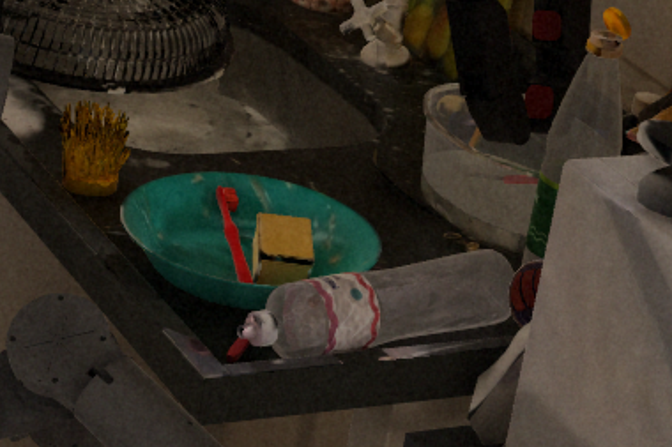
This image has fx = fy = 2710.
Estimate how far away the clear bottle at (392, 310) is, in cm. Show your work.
True size ≈ 5.8 cm
Edge pixels: (385, 268), (397, 339)
Apparent size = √((397 - 385)² + (339 - 268)²) = 72 px
Distance from the camera = focal length × true size / apparent size = 2710 × 5.8 / 72 = 218.3 cm
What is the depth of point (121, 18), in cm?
264.4
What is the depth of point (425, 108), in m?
2.468
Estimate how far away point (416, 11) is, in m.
2.849
